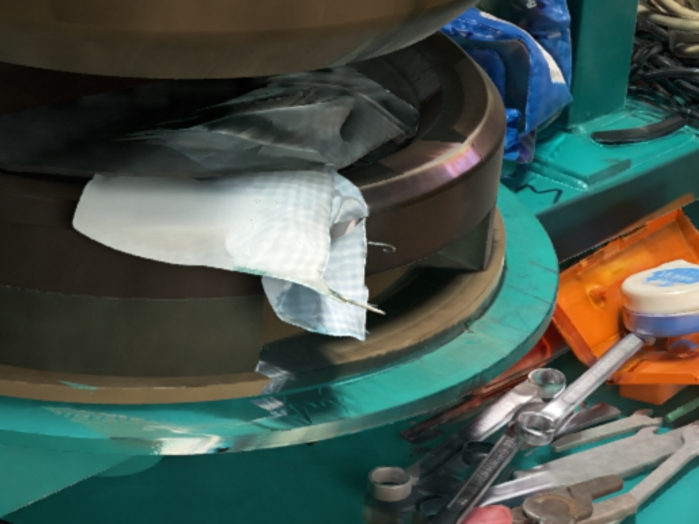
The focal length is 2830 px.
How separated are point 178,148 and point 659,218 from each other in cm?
49.6

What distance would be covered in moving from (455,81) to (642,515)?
26.1cm

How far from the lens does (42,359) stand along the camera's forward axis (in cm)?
132.0

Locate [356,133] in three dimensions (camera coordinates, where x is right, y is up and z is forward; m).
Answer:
(0.004, 0.062, 1.373)

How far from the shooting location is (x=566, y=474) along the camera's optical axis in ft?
5.120

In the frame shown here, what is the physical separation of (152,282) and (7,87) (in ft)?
0.661

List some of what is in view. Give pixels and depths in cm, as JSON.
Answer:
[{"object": "black curved strip", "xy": [667, 127], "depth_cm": 171.1}, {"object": "pink handled pliers", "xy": [495, 519], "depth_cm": 149.0}, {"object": "white cloth", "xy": [155, 183], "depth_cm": 130.7}, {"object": "open-ended spanner", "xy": [645, 488], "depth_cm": 155.2}, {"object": "white tape measure", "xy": [682, 298], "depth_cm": 164.8}]

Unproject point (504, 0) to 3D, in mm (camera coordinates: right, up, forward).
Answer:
(91, 153, 1660)

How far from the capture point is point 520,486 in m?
1.543

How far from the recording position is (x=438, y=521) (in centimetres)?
146.9

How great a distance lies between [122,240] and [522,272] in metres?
0.285

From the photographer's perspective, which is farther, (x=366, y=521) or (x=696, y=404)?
(x=696, y=404)

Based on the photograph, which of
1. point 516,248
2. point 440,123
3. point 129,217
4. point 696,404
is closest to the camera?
point 129,217

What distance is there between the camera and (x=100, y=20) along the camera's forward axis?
124.2 centimetres

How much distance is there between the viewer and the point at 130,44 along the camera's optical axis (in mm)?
1251

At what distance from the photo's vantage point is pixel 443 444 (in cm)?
158.0

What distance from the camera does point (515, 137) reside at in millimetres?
1619

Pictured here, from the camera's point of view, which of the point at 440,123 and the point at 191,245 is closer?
the point at 191,245
